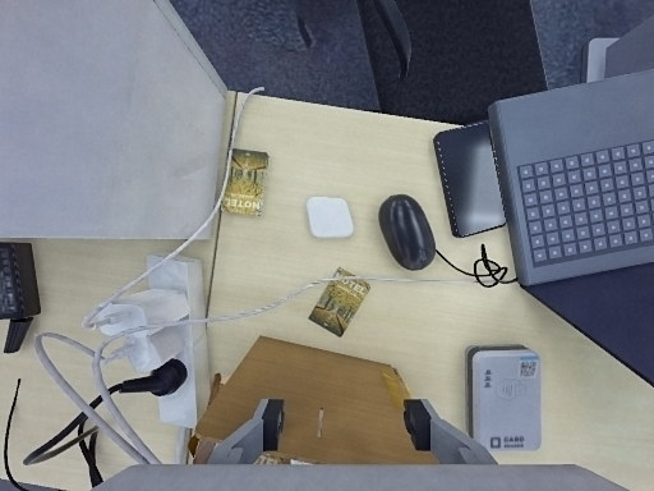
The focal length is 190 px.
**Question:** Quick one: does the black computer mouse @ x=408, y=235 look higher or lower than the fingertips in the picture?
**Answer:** higher

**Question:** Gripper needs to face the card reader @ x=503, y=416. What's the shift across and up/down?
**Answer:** 21.7 centimeters to the right, then 11.0 centimeters down

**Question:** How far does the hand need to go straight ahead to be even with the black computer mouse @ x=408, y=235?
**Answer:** 10.4 centimeters

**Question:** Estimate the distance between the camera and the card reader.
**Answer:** 24.8 centimeters

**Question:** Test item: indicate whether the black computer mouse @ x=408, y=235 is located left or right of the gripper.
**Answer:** right

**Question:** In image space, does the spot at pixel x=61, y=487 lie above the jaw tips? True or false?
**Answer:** false

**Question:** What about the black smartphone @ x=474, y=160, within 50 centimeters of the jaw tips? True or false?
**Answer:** true

